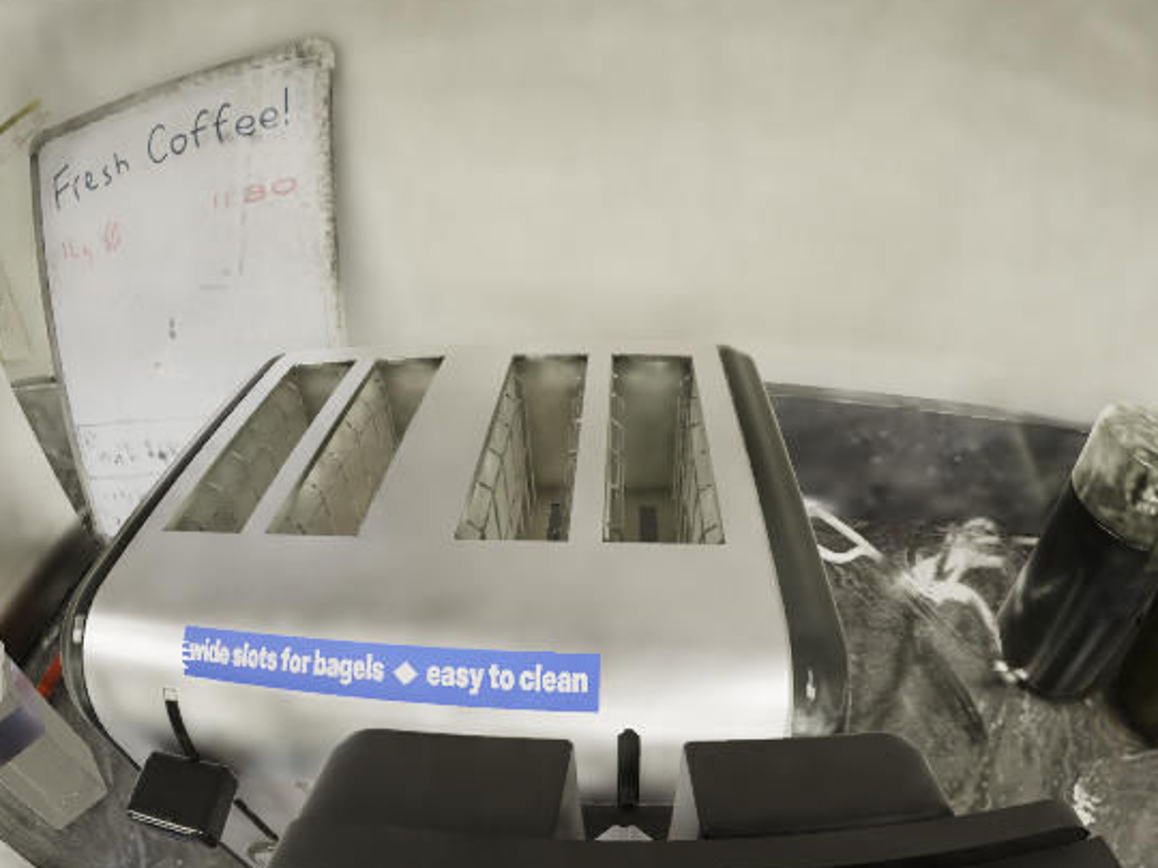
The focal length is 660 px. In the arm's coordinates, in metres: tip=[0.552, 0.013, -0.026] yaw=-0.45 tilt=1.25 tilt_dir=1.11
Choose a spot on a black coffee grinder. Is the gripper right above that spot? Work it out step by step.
Black coffee grinder: pixel (1077, 581)
Where the gripper would land: (622, 854)
Error right in the image ≈ 0.261 m
Error up in the image ≈ 0.153 m
Image right, in the arm's axes = (cos(yaw), sin(yaw)) = (cos(-0.45), sin(-0.45)) = (0.900, -0.435)
Image up, in the arm's axes = (-sin(yaw), cos(yaw)) = (0.435, 0.900)
Move = error right · image right + error up · image up = 0.261 · (0.900, -0.435) + 0.153 · (0.435, 0.900) = (0.301, 0.024) m
New position = tip + move = (0.552, 0.013) + (0.301, 0.024) = (0.853, 0.037) m
Length of the move = √(0.301² + 0.024²) = 0.302 m
Lined up (within 0.02 m)? 0.302 ≥ 0.02, so no
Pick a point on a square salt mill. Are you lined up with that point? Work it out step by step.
Square salt mill: pixel (61, 770)
Where the gripper would land: (622, 854)
Error right in the image ≈ -0.320 m
Error up in the image ≈ 0.041 m
Image right, in the arm's axes = (cos(yaw), sin(yaw)) = (cos(-0.45), sin(-0.45)) = (0.900, -0.435)
Image up, in the arm's axes = (-sin(yaw), cos(yaw)) = (0.435, 0.900)
Move = error right · image right + error up · image up = -0.320 · (0.900, -0.435) + 0.041 · (0.435, 0.900) = (-0.270, 0.176) m
New position = tip + move = (0.552, 0.013) + (-0.270, 0.176) = (0.282, 0.189) m
Length of the move = √((-0.270)² + 0.176²) = 0.322 m
Lined up (within 0.02 m)? 0.322 ≥ 0.02, so no
